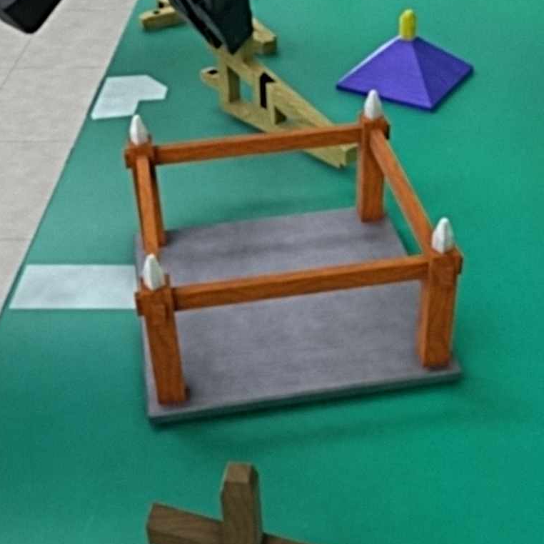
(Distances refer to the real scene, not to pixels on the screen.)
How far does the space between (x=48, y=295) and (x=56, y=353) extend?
0.060m

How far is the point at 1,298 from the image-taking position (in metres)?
1.979

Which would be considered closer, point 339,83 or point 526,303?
point 526,303

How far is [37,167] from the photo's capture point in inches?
94.66

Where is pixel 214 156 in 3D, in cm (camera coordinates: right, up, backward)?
(-3.8, 7.7, -63.2)

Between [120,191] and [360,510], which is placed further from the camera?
[120,191]

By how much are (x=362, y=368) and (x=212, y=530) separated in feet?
0.589

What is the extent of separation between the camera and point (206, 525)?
1.327ft

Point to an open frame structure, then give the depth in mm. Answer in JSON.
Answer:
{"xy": [333, 300], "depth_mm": 608}

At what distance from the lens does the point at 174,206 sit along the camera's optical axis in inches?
28.49

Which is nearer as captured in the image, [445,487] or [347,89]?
[445,487]

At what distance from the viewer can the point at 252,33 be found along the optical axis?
30.22 inches

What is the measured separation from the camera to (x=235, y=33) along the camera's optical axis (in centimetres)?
74.6

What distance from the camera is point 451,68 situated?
2.844ft

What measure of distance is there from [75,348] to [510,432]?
0.891 ft

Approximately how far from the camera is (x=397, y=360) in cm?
55.9

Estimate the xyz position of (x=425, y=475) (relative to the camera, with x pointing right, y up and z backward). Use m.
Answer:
(0.082, -0.109, -0.502)

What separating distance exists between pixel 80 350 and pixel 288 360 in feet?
0.442

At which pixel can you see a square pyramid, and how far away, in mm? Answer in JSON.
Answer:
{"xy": [389, 75], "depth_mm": 849}
